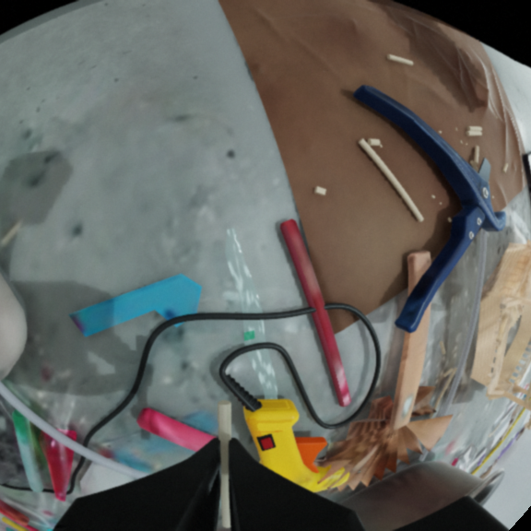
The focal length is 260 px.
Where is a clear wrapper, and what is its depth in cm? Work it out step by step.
Position in the image: (234, 254)
Opposite edges: (227, 229), (253, 313)
Size in the image = √((253 - 227)² + (313 - 229)²) = 88 px
Real size ≈ 4.9 cm
Depth = focal length × real size / size in the image = 260 × 4.9 / 88 = 14.5 cm
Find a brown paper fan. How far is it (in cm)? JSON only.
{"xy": [363, 444], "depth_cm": 16.6}
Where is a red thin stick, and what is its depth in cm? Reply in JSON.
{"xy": [300, 261], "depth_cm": 14.2}
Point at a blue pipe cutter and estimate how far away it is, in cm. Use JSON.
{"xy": [473, 190], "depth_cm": 13.9}
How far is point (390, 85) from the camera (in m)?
0.144
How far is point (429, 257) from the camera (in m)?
0.152
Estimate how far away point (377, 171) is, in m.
0.150
